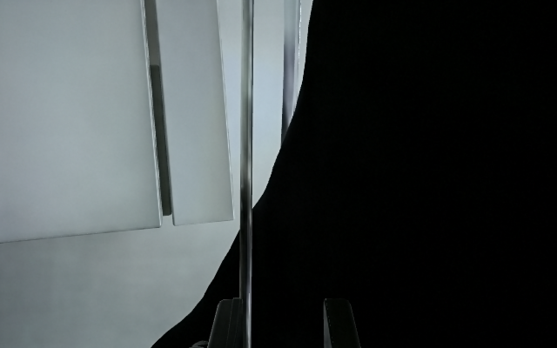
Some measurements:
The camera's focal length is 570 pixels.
the surface at (8, 177) distance from the surface at (166, 86)	50 mm
depth to the surface at (179, 130)	166 mm
the surface at (520, 81) depth from viewpoint	155 mm
nearest pick (the surface at (369, 347), the surface at (522, 280))	The surface at (522, 280)
Euclidean the surface at (179, 130)–the surface at (439, 321)	98 mm
